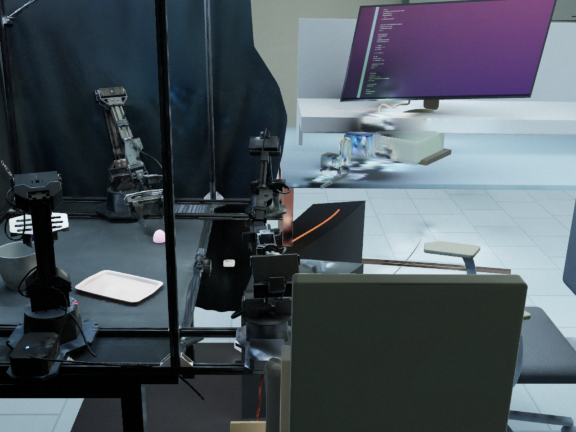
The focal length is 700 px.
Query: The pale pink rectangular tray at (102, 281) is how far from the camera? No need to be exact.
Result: Roughly 2.1 m from the viewpoint.
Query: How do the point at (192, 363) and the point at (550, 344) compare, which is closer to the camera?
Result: Should be the point at (192, 363).
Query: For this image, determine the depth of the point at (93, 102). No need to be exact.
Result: Estimated at 2.7 m.
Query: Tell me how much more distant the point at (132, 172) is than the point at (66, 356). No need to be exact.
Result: Estimated 0.8 m.
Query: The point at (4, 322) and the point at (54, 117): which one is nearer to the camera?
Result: Should be the point at (4, 322).
